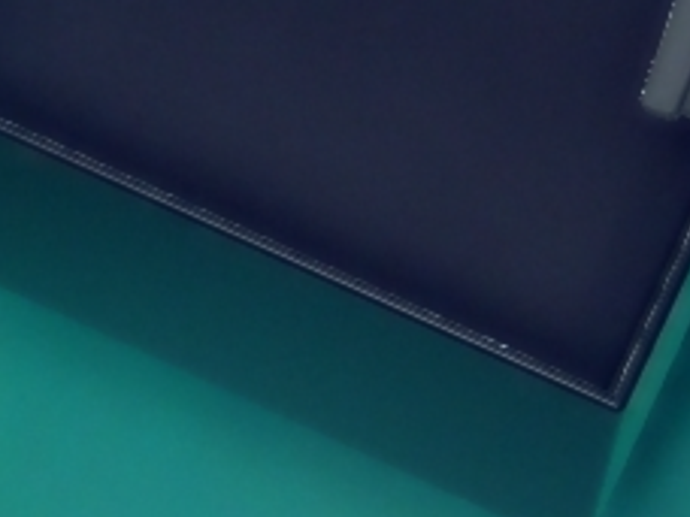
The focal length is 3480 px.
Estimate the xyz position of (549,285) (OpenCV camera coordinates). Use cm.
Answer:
(2.2, 0.3, 36.7)

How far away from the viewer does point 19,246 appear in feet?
1.32

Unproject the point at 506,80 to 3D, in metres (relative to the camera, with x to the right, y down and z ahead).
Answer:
(0.017, -0.019, 0.373)

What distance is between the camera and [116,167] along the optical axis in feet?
1.22

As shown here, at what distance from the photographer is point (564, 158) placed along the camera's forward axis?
0.37m

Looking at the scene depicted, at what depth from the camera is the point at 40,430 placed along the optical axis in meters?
0.45

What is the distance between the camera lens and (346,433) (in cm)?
41.6

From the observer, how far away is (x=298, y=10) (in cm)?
37.6

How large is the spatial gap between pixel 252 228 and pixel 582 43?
0.04 m

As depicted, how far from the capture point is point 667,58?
35.0 centimetres

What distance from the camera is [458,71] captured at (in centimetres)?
37.4

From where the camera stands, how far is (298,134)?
37.2 centimetres

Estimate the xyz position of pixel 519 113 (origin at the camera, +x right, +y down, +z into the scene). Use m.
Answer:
(0.019, -0.016, 0.372)

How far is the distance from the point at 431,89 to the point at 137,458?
9.4 cm
